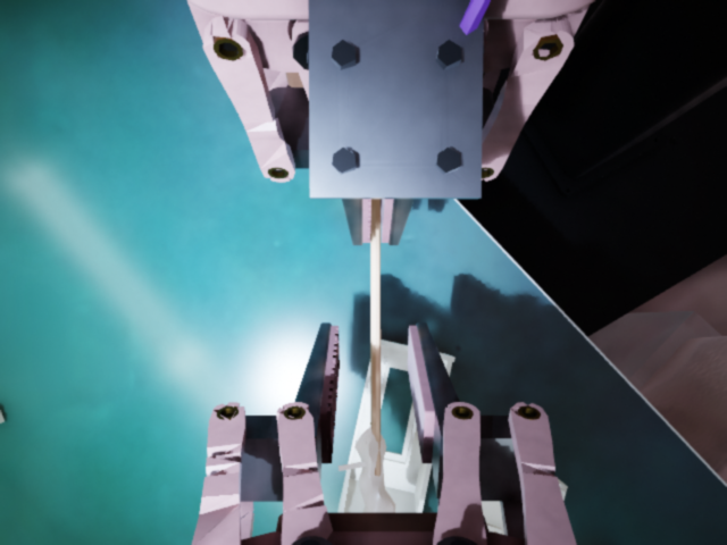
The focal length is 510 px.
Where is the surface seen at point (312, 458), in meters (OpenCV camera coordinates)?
(-0.012, 0.045, 0.123)

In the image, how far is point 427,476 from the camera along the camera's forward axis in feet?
0.942

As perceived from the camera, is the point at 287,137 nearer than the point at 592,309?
Yes

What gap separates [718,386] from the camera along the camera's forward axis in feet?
1.902

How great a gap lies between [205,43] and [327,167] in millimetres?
46

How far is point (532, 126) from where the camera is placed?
77.7cm

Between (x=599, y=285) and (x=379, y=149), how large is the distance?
772 millimetres

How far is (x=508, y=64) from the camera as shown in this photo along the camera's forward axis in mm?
113

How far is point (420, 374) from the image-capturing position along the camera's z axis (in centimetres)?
16.8

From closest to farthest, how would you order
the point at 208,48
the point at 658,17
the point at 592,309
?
the point at 208,48 < the point at 658,17 < the point at 592,309

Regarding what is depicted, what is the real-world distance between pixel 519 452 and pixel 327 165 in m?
0.088

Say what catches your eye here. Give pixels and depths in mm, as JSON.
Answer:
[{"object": "wooden stick", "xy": [367, 452], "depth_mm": 201}]

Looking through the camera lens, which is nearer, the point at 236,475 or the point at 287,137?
the point at 236,475

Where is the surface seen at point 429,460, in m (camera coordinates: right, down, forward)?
(0.020, 0.058, 0.155)

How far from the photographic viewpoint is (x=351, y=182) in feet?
0.262

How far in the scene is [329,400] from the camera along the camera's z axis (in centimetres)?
15.5

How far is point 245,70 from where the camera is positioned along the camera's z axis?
10.9 centimetres

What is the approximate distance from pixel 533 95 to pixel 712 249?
81.8cm
